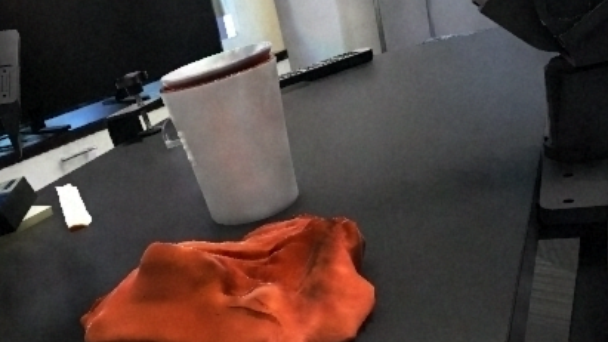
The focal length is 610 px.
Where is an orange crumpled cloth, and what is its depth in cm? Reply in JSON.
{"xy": [250, 332], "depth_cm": 29.0}
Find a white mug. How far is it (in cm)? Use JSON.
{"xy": [215, 126], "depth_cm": 42.8}
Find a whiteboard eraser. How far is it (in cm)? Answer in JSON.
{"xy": [6, 216], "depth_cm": 59.7}
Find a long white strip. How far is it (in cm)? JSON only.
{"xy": [71, 205], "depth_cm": 64.9}
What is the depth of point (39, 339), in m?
0.381
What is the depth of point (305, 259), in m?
0.331
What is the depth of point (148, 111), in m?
2.265
